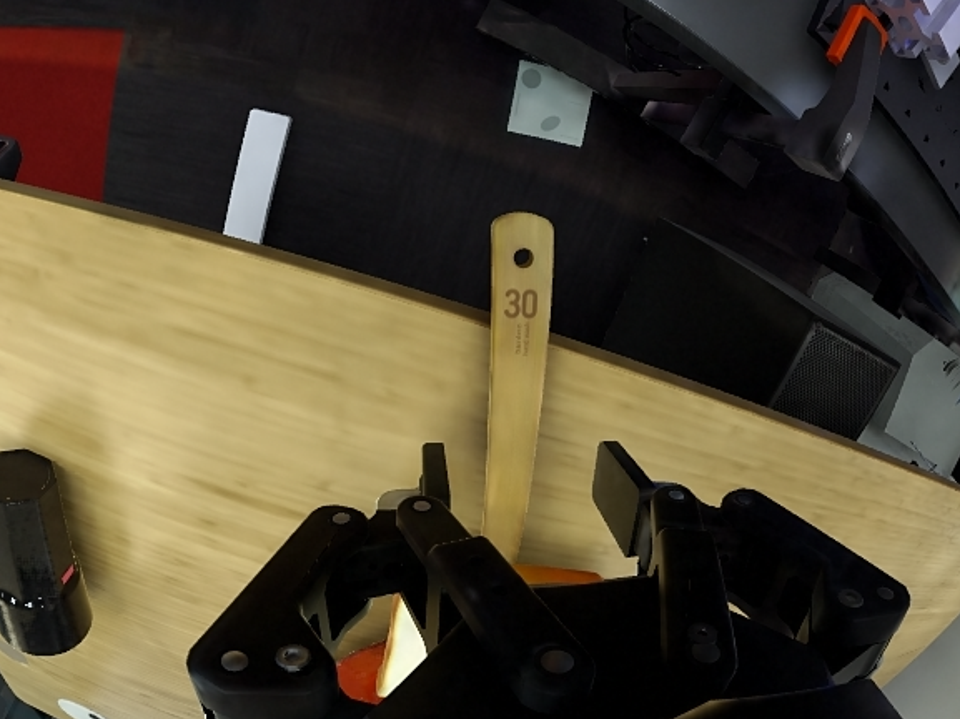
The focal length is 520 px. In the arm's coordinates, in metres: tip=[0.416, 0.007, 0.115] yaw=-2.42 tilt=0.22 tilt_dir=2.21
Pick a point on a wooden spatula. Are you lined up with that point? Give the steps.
Wooden spatula: at (518, 333)
Where the gripper would land: (504, 393)
Offset right in the picture ≈ 0.004 m
Offset up in the picture ≈ 0.024 m
Picture right, in the arm's axes = (cos(yaw), sin(yaw)) = (cos(-2.42), sin(-2.42)) = (-0.751, -0.661)
Picture up, in the arm's axes = (-sin(yaw), cos(yaw)) = (0.661, -0.751)
Move = offset right × picture right + offset up × picture up = 0.004 × (-0.751, -0.661) + 0.024 × (0.661, -0.751) = (0.013, -0.021) m
Goal = tip + move = (0.416, 0.007) + (0.013, -0.021) = (0.429, -0.014) m
Distance to move = √(0.013² + (-0.021)²) = 0.025 m
Lined up (within 0.02 m)? 0.025 ≥ 0.02, so no
